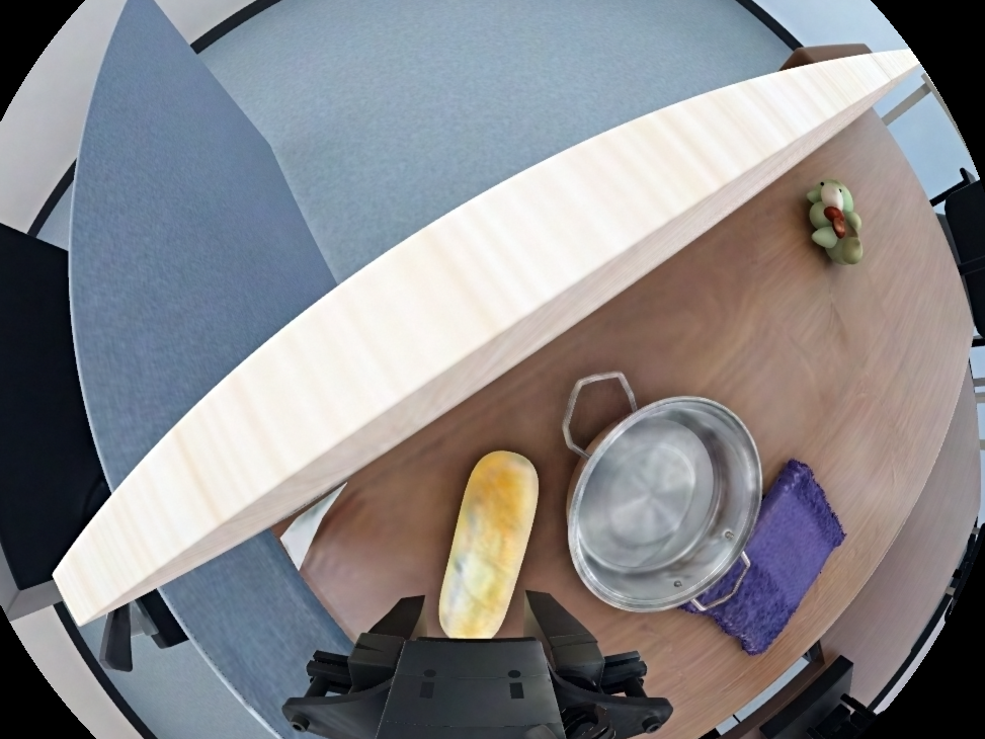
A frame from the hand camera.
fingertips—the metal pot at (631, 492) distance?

9.8 cm

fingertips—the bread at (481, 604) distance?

2.4 cm

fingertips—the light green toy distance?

31.4 cm

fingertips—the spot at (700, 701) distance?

21.7 cm

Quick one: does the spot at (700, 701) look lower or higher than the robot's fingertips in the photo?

lower

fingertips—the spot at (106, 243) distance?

32.4 cm

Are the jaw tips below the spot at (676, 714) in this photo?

no

